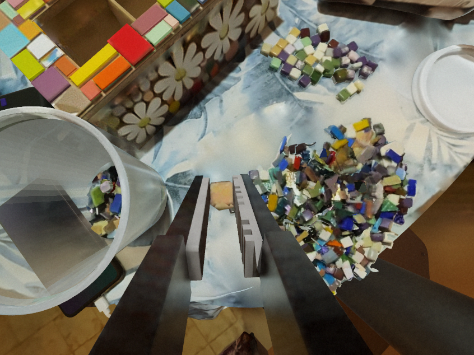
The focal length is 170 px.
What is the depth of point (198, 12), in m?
0.135
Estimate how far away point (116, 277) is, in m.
0.196
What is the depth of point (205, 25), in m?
0.158
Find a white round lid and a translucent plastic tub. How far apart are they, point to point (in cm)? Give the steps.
White round lid: at (468, 93), depth ≈ 22.4 cm
Translucent plastic tub: at (9, 191), depth ≈ 12.7 cm
Difference in the image plane ≈ 50.3 cm
Depth difference = 22.4 − 12.7 = 9.7 cm
Straight-line distance = √(difference in the image plane² + depth difference²) = √(50.3² + 9.7²) = 51.2 cm
